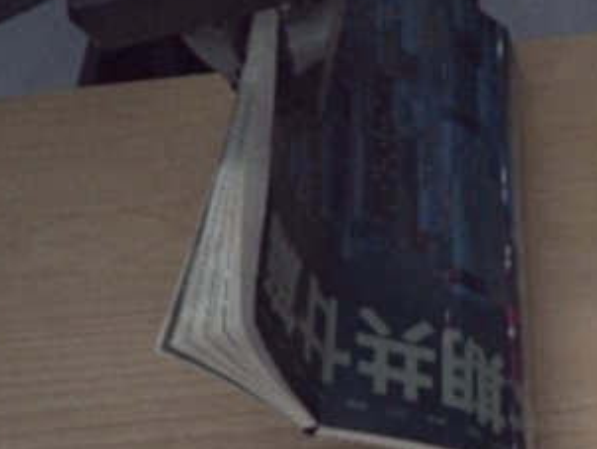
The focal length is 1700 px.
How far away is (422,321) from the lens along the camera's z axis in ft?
2.179

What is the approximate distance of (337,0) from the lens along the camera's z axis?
64.1 centimetres

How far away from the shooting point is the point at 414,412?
2.082ft

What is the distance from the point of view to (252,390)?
60.7 cm

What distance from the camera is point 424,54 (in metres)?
0.767

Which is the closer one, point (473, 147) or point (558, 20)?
point (473, 147)

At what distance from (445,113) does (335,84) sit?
54 mm

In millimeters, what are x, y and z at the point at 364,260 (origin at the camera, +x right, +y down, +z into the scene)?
(26, 14, 675)

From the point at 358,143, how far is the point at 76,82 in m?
0.652

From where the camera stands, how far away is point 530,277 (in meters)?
0.753

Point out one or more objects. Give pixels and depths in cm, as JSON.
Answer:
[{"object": "magazine", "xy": [410, 159], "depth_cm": 72.1}]

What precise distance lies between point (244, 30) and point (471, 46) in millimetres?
153

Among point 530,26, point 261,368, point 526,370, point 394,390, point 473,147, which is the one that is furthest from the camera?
point 530,26

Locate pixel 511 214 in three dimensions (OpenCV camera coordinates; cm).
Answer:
(9.2, -0.4, 73.5)

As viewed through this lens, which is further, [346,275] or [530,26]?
[530,26]

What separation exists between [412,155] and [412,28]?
0.080m

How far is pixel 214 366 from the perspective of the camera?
1.964 ft

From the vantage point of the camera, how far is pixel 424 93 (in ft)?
2.462
